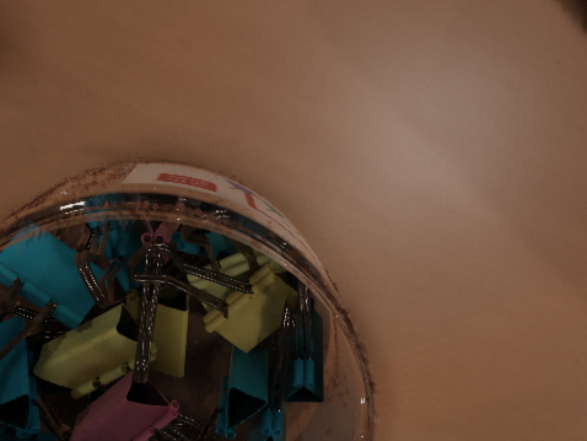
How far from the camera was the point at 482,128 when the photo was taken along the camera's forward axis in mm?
204

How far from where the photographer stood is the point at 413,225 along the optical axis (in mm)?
207

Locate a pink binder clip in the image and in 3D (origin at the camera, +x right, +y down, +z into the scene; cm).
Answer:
(141, 345), at (-3.6, 3.0, 16.9)

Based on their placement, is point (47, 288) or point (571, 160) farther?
point (571, 160)

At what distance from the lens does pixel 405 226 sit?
8.16 inches

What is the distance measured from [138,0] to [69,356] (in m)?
0.093

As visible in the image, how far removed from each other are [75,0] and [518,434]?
0.188 metres

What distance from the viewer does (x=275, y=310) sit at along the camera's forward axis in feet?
0.615

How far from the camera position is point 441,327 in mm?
215

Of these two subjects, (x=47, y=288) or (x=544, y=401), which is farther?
(x=544, y=401)

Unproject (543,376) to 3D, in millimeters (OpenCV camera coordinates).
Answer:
(83, 52, 223)

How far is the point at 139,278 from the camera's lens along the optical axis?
0.556ft

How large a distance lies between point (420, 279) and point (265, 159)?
0.060 m

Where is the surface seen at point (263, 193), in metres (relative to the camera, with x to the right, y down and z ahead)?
(-0.008, -0.008, 0.200)

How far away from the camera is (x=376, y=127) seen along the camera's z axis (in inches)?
7.90

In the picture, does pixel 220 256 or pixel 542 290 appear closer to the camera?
pixel 220 256

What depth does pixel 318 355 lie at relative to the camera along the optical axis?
194 mm

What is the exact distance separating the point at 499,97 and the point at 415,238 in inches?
1.90
